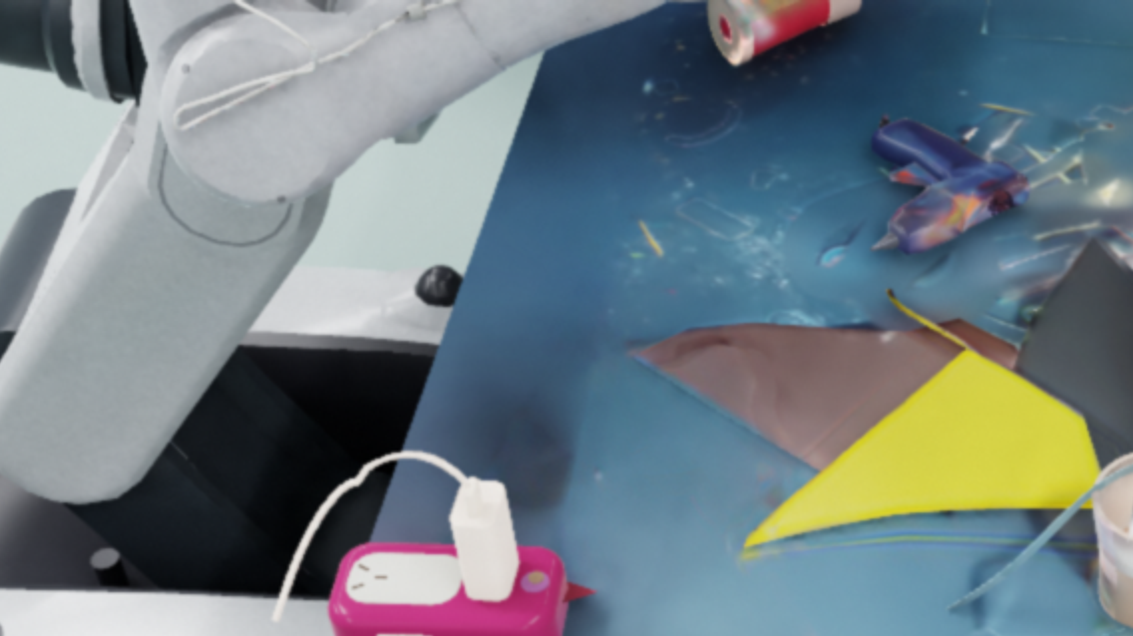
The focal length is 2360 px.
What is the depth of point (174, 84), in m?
1.22
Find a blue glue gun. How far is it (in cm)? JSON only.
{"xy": [960, 198], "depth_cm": 144.9}
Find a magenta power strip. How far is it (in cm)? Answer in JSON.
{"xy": [379, 579], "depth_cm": 124.1}
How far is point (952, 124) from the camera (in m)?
1.54
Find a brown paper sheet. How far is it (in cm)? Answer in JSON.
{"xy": [790, 371], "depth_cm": 138.0}
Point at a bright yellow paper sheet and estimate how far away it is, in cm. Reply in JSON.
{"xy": [1000, 455], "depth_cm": 131.1}
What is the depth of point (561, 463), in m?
1.34
